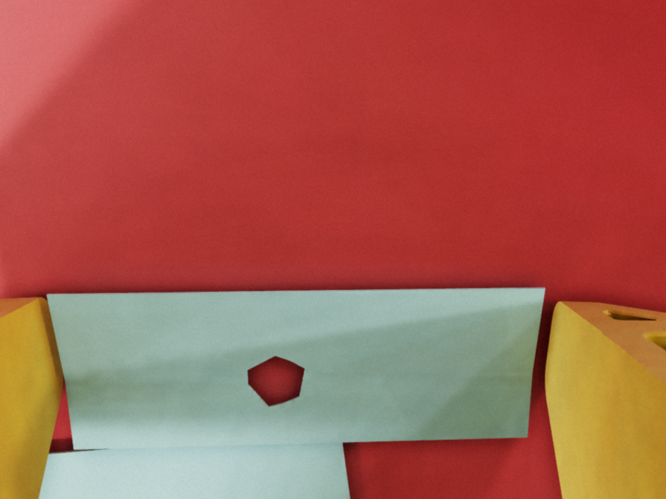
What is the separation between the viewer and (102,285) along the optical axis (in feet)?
0.366

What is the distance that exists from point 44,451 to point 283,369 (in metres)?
0.033

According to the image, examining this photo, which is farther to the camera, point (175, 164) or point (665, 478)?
point (175, 164)

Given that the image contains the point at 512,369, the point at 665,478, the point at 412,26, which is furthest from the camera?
the point at 512,369

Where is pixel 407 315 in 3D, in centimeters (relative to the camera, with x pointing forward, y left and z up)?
(11.0, -1.0, -0.9)

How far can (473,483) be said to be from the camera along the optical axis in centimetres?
12.8

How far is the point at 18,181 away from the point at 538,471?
0.274 feet

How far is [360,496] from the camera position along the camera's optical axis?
0.423 ft

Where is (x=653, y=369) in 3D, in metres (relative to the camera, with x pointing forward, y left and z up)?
(0.074, -0.028, -0.011)

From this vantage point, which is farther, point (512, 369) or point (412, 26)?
point (512, 369)

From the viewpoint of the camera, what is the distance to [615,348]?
8.4 cm

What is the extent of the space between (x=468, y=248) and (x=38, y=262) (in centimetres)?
5.5

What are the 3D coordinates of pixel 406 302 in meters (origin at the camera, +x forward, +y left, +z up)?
(0.109, -0.010, -0.007)

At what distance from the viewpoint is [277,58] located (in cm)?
9.7

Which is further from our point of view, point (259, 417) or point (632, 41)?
point (259, 417)

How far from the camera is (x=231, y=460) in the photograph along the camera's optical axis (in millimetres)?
122

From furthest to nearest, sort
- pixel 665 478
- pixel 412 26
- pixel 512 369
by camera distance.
1. pixel 512 369
2. pixel 412 26
3. pixel 665 478

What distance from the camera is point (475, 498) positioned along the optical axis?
0.129 m

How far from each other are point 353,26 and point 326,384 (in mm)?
48

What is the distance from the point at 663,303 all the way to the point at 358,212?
4.3cm

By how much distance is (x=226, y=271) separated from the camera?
0.362 ft

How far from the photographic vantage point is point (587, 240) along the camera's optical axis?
108mm

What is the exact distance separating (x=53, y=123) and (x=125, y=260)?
2.0cm
